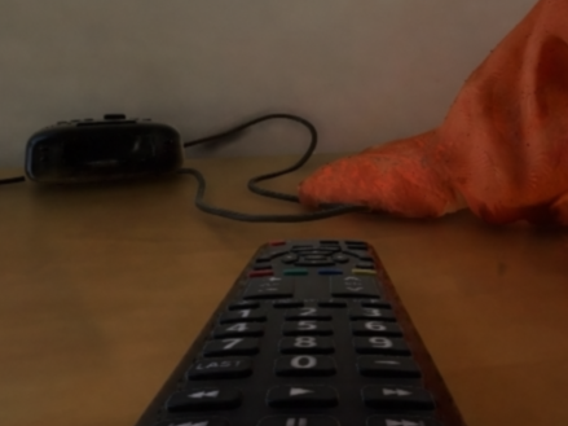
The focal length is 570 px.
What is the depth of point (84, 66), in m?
0.479
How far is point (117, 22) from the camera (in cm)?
47.8
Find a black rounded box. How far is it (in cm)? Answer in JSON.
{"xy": [98, 143], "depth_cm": 40.5}
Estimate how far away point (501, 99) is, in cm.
33.9
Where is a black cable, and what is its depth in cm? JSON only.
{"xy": [205, 207], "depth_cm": 32.9}
